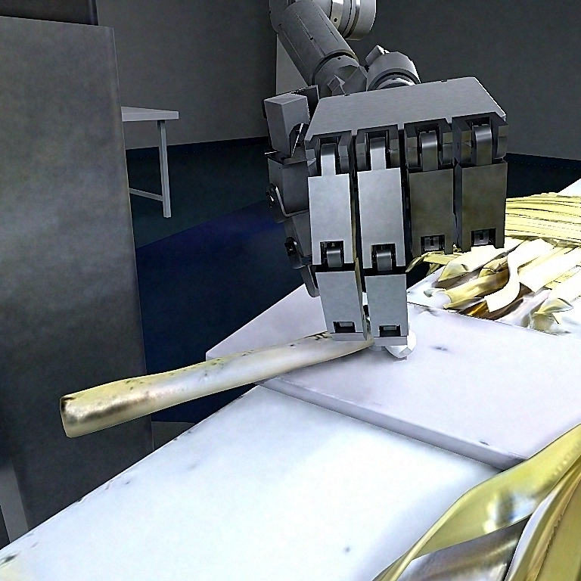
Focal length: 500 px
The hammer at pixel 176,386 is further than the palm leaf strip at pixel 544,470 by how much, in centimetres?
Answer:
5.5 cm.
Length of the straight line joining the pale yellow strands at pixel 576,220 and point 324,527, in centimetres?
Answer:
80.6 cm.
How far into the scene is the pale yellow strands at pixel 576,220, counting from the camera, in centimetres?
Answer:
87.2 cm.
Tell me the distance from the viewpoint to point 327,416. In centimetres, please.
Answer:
36.9 cm.
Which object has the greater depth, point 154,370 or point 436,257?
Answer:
Point 154,370.
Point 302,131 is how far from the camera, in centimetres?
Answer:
38.6 cm.
